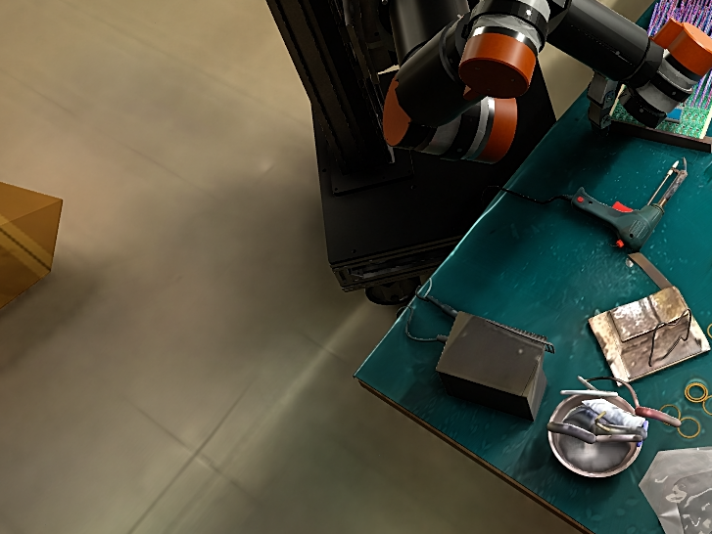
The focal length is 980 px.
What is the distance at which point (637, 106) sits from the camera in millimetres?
1285

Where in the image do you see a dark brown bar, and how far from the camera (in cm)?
[640,131], 169.5 cm

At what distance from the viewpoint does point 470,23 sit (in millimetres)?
1186

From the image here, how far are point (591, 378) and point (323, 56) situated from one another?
868 millimetres

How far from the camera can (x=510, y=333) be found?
1.470 m

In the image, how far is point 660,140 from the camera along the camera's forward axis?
168.9 centimetres

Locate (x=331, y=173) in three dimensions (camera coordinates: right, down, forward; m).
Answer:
(-0.056, -0.216, 2.250)

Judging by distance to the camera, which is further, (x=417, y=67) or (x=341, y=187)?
(x=341, y=187)

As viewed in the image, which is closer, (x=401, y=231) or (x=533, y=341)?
(x=533, y=341)

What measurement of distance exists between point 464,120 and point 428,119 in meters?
0.088

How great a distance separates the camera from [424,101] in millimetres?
1320

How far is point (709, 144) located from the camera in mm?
1636

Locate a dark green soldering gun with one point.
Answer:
(613, 217)

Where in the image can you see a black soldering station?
(492, 370)

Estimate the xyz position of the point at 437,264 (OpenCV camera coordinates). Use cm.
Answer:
(18.3, -0.6, 219.5)

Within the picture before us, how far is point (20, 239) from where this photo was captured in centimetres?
266.6

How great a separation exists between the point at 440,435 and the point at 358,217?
76.5cm

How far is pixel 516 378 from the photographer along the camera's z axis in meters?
1.428

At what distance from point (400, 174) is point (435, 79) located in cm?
92.9
